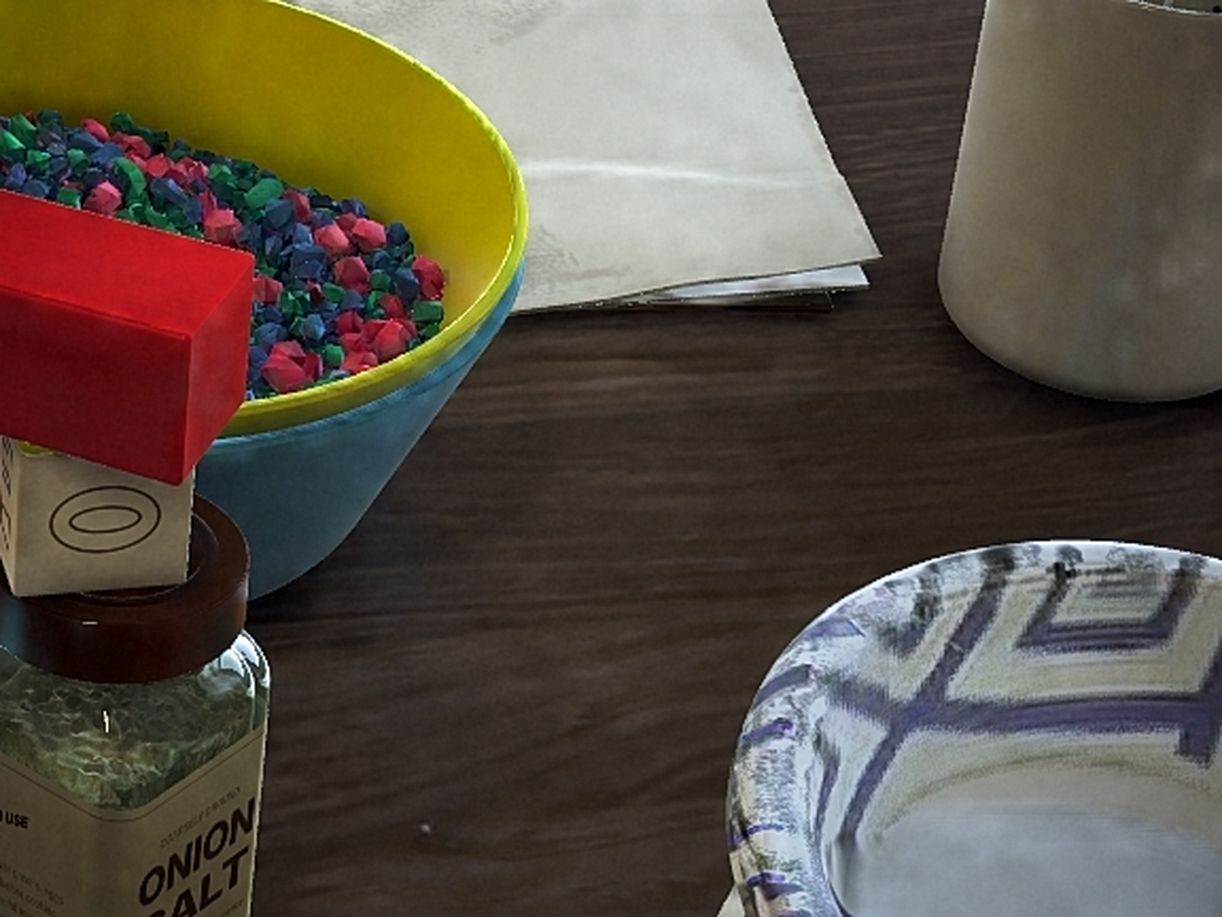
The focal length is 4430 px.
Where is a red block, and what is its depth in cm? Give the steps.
Position in the image: (79, 359)
Edge pixels: (16, 439), (76, 208)
Apparent span = sqrt((76 - 16)**2 + (439 - 208)**2) = 239 px
Real span ~ 3.9 cm
Distance from the camera = focal length * real span / apparent span = 4430 * 3.9 / 239 = 72.3 cm
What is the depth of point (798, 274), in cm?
103.2
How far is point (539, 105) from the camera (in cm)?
106.3
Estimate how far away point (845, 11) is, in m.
1.154
